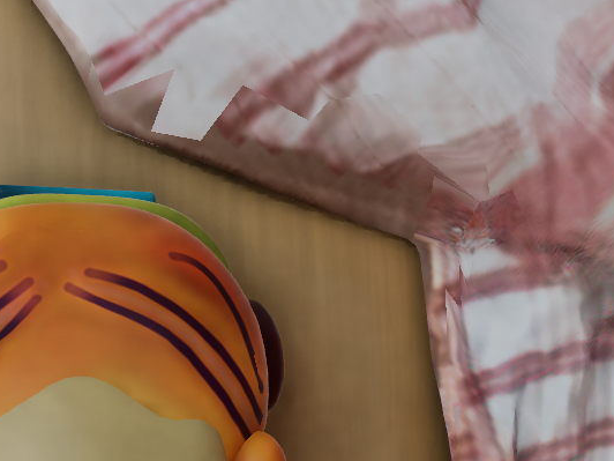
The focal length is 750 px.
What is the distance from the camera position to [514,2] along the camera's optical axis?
0.214 metres

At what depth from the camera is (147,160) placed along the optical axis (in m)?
0.190

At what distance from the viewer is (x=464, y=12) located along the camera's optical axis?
0.192m

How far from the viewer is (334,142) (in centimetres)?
18.8

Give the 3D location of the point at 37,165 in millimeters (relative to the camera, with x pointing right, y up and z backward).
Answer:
(-67, 17, -179)

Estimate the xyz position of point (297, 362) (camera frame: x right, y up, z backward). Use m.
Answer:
(-0.002, -0.035, -0.200)

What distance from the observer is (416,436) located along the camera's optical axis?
21.2 centimetres

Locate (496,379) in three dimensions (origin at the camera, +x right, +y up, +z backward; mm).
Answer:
(56, -42, -213)

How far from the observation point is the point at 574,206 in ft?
0.678

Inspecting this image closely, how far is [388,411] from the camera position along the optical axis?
0.688 ft

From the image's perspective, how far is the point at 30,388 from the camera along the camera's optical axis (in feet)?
0.386

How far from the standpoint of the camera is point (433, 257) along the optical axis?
21.5 cm
